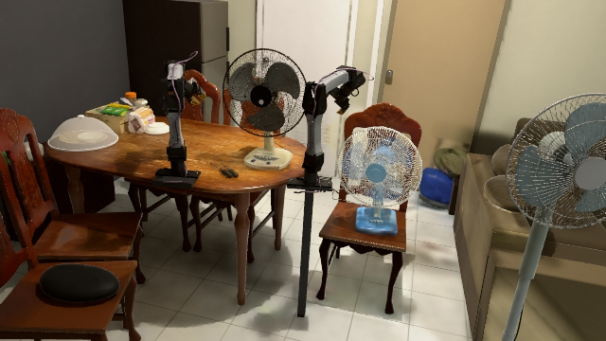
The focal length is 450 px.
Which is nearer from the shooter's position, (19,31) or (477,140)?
(19,31)

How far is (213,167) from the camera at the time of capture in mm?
2286

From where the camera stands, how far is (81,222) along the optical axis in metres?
2.312

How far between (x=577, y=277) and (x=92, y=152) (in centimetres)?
235.3

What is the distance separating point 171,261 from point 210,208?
47.4 centimetres

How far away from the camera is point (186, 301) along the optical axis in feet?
8.041

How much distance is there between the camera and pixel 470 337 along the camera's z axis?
2320 mm

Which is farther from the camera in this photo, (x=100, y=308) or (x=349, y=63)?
(x=349, y=63)

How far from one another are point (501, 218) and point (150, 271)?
1949 millimetres

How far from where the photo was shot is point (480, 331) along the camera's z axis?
209.4 centimetres

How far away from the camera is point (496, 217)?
2.112m

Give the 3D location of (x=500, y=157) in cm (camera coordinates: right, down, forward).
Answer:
(117.1, -7.6, 269.2)

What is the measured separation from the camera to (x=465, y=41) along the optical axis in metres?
3.460

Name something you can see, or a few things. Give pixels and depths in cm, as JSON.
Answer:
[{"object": "white dome cover", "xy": [98, 135], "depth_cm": 244.3}, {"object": "black oval cushion", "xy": [73, 284], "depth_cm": 174.2}, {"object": "wooden chair", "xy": [340, 233], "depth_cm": 236.6}, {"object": "dining chair", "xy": [228, 202], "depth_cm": 268.9}]

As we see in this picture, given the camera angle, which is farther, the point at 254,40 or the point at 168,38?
the point at 254,40

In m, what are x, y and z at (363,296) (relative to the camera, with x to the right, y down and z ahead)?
(0.341, 0.717, 2.575)

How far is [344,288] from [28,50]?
2409 millimetres

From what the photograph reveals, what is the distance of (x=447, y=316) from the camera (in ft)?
8.065
